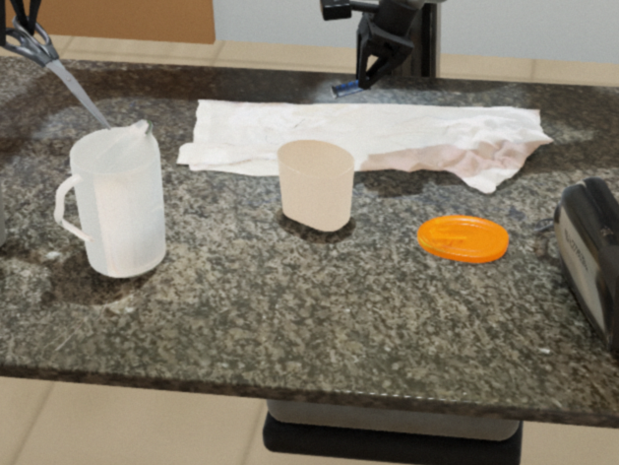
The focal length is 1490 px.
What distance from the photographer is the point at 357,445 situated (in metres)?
2.798

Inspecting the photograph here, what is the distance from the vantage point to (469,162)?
7.566ft

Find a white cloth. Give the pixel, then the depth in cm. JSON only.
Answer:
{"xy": [498, 141], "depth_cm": 233.8}

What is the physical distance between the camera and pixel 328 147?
220.4 centimetres

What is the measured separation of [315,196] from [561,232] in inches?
13.96

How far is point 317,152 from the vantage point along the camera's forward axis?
2.217m

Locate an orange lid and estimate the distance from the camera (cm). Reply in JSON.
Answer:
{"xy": [457, 245], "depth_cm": 213.4}

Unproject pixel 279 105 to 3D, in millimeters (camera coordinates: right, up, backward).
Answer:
(-49, 210, -2484)

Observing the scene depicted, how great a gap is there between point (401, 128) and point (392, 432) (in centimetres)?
67.0

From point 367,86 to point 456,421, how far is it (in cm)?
78.1

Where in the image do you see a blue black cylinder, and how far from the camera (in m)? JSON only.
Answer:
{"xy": [343, 89], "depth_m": 2.227}

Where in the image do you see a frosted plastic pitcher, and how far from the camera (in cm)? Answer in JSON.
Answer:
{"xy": [111, 207], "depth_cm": 203.1}

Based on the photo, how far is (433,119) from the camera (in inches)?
95.50

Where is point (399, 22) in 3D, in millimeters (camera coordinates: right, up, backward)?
(129, 304, -2159)

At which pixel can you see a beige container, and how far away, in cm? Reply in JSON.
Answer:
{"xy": [308, 186], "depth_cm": 214.3}

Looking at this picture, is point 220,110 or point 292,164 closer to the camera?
point 292,164

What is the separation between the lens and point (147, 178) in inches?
79.94

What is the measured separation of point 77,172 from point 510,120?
0.753 metres

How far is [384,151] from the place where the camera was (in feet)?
7.719

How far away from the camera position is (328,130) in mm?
2408

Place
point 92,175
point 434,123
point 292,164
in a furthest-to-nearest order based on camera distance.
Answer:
point 434,123 → point 292,164 → point 92,175

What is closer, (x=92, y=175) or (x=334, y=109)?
(x=92, y=175)
